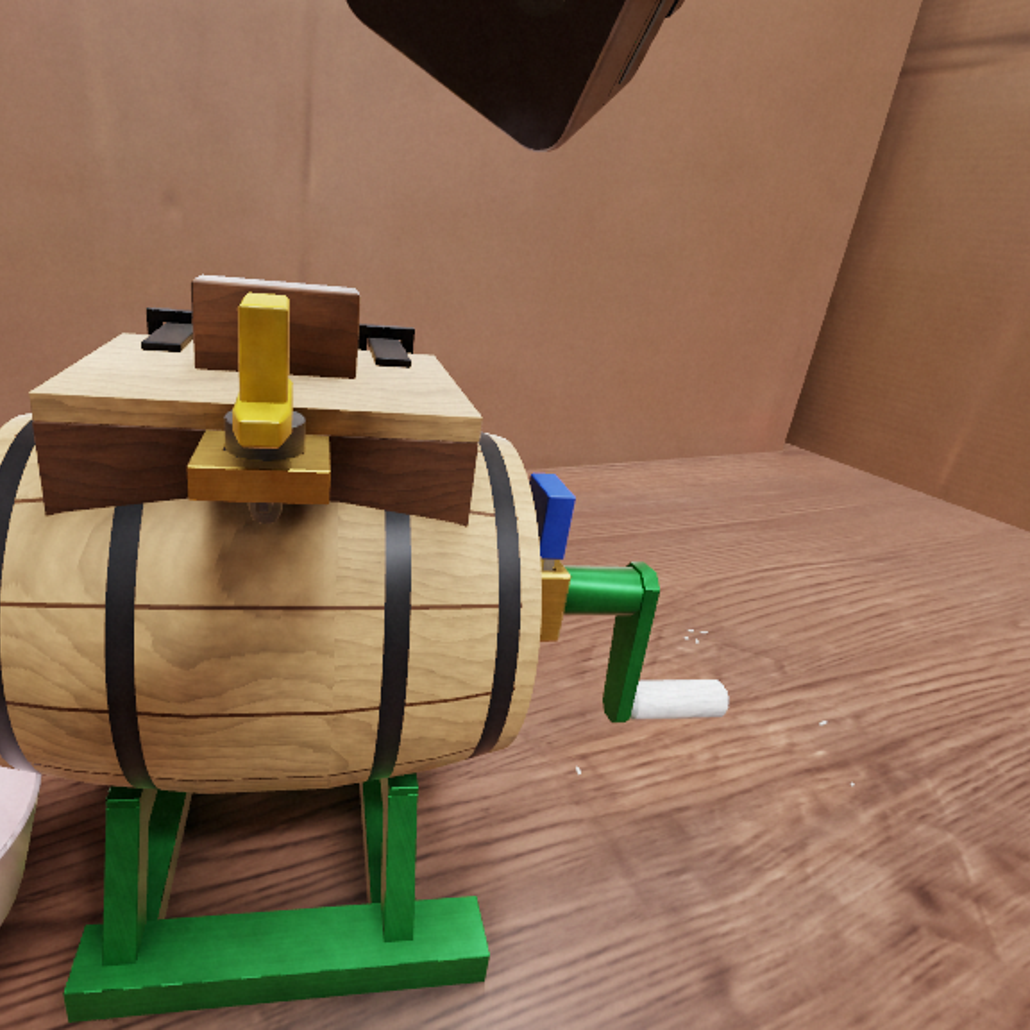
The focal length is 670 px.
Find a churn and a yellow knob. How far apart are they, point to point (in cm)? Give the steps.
Churn: at (70, 626), depth ≈ 16.3 cm
Yellow knob: at (270, 428), depth ≈ 13.2 cm
Offset across the image ≈ 7.1 cm
Depth offset = 16.3 - 13.2 = 3.1 cm
Distance = √(offset across the image² + depth offset²) = √(7.1² + 3.1²) = 7.7 cm
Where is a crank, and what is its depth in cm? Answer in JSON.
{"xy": [691, 701], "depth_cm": 26.8}
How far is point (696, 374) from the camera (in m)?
0.783
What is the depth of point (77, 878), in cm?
25.1
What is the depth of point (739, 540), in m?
0.609
